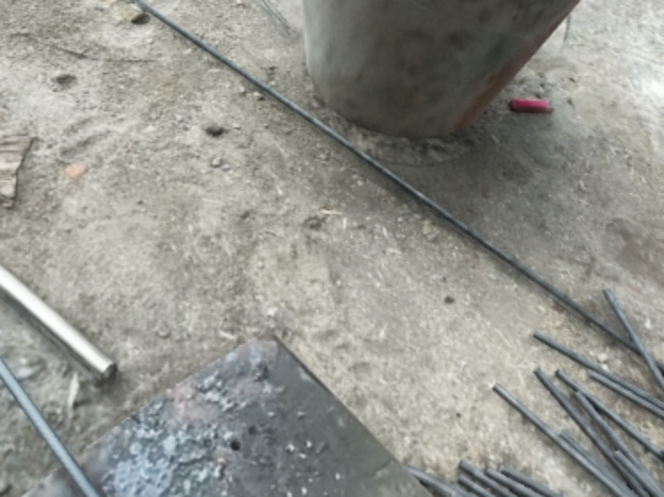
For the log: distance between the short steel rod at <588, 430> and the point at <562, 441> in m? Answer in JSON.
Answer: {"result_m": 0.026}
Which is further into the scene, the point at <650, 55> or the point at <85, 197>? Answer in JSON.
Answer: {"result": "point at <650, 55>"}
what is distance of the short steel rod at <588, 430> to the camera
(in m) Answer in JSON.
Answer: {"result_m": 0.425}
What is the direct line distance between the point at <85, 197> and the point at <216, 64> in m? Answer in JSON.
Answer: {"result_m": 0.189}
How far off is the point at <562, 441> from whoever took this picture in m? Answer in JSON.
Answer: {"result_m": 0.414}
